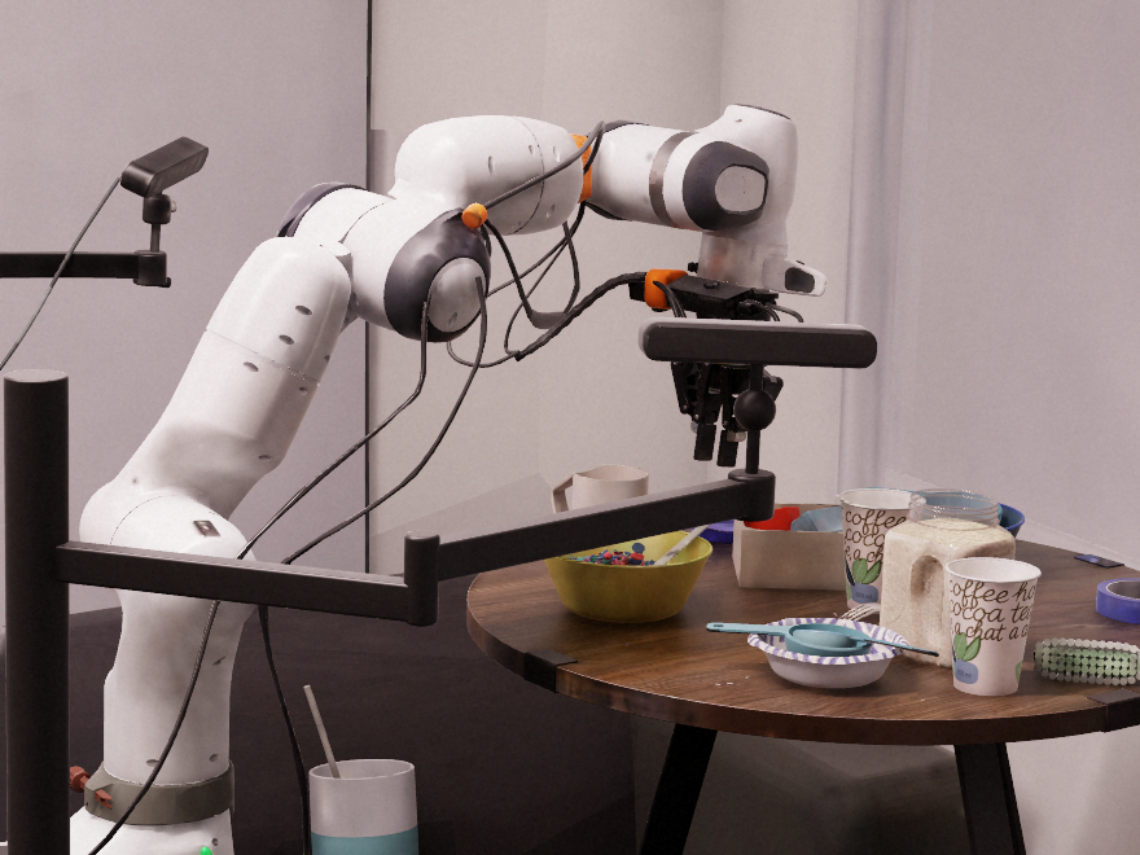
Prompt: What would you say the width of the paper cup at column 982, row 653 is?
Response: Around 0.07 m, I'd say.

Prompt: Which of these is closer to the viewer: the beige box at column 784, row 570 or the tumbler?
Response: The beige box is the nearer one.

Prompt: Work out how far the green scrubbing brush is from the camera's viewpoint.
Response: The green scrubbing brush sits about 2.93 m away.

